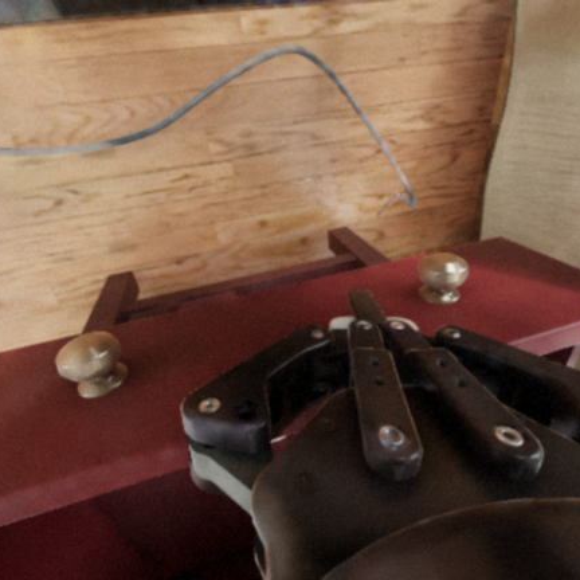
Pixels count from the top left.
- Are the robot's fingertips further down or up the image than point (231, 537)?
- up
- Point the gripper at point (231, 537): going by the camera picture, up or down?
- down
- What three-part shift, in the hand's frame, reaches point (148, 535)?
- left by 0.166 m, down by 0.251 m, forward by 0.040 m
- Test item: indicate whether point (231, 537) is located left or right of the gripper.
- left
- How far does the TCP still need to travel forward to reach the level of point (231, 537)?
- 0.064 m
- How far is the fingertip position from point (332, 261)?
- 0.384 m
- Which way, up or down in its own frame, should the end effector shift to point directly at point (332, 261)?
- down
